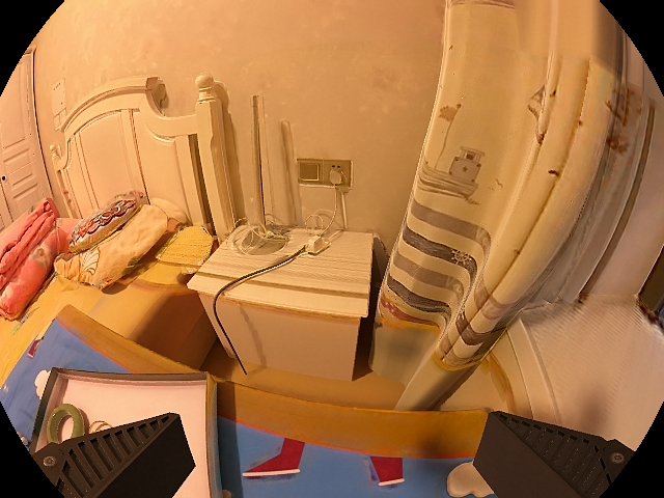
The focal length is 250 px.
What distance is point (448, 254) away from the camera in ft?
1.573

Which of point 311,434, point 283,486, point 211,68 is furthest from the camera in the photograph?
point 211,68

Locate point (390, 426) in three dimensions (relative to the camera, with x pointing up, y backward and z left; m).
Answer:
(-0.193, -0.220, -0.063)

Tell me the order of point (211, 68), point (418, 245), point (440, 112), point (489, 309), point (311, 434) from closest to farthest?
point (311, 434) < point (489, 309) < point (440, 112) < point (418, 245) < point (211, 68)

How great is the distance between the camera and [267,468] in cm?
17.8

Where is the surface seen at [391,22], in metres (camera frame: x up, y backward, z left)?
(0.658, -0.506, -0.173)

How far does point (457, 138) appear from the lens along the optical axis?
15.09 inches

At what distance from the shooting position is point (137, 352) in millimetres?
276

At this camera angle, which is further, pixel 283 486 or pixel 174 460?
pixel 283 486

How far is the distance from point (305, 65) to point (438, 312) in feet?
2.553

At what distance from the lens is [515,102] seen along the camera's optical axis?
0.965ft

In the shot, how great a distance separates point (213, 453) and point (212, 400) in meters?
0.064

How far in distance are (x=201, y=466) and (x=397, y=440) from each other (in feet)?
0.688

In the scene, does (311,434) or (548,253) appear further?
(311,434)

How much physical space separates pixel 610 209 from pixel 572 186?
5.20 inches

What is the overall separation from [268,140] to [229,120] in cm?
16.6

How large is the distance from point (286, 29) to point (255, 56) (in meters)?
0.134

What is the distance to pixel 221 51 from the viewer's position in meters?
0.609

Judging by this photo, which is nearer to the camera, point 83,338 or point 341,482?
point 341,482

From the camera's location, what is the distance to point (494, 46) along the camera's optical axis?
26.1cm

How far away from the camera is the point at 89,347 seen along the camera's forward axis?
0.260 metres

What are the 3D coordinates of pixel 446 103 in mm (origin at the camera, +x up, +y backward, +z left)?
(274, -384, -215)

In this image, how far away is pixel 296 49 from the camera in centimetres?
59.5
